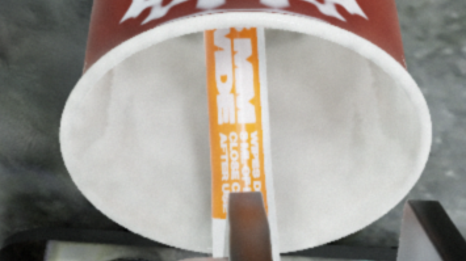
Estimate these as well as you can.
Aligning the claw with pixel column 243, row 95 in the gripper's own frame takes 1.6 cm left and 1.5 cm up.
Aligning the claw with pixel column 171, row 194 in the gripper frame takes 3.7 cm left and 1.8 cm down.
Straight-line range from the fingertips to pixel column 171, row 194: 7.4 cm.
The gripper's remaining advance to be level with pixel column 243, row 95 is 5.4 cm.
